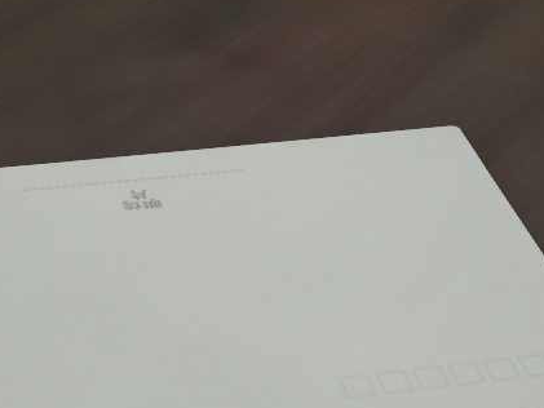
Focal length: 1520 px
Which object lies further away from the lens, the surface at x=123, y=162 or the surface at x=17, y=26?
the surface at x=17, y=26
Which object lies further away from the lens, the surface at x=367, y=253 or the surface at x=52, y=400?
the surface at x=367, y=253
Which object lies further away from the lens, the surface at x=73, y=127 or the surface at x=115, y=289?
the surface at x=73, y=127
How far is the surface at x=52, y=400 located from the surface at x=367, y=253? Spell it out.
seven centimetres
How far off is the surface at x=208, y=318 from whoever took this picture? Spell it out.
twenty-eight centimetres
